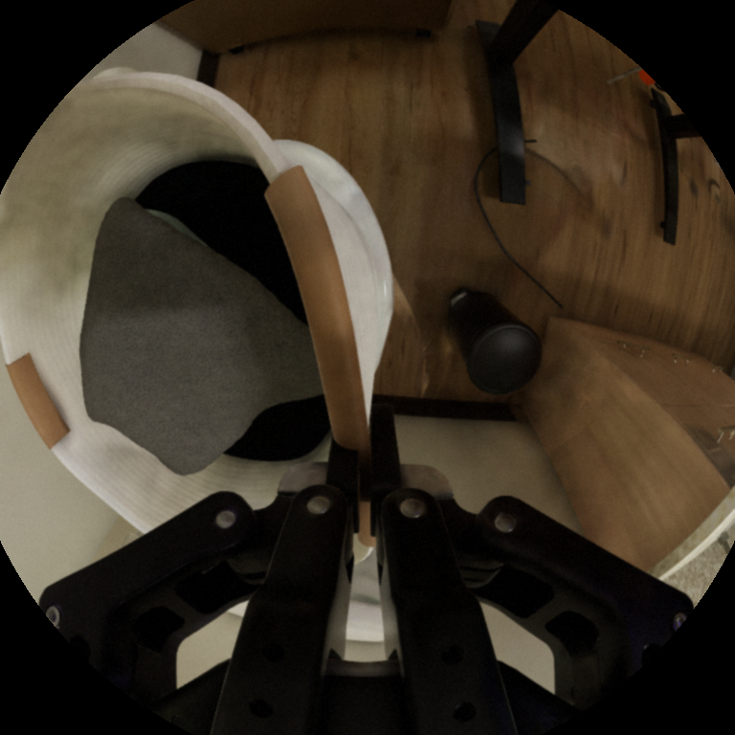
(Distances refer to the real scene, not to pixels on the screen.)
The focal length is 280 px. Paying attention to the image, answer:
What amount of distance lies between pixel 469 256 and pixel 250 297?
2.567ft

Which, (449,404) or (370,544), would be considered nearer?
(370,544)

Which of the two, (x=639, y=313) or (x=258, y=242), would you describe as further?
(x=639, y=313)

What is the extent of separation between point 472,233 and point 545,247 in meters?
0.26

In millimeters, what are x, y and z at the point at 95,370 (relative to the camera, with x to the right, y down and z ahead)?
(-210, 3, 143)

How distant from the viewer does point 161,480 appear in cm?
27.8

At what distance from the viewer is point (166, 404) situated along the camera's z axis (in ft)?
0.59

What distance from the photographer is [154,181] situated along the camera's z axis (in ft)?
0.59

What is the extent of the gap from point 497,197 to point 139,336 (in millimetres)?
900

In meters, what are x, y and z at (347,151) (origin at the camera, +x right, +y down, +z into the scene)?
(-0.057, -0.629, 0.646)

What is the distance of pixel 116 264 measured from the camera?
4.88 inches

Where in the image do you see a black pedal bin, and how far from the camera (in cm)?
(485,341), 60.4 cm

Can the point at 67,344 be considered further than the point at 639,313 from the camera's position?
No

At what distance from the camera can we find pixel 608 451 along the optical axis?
1.597 ft

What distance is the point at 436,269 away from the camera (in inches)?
31.65

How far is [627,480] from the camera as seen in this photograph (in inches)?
15.65

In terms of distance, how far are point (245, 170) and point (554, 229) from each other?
2.983ft

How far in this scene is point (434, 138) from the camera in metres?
0.60

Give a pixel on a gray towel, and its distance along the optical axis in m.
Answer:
(211, 341), 0.165 m
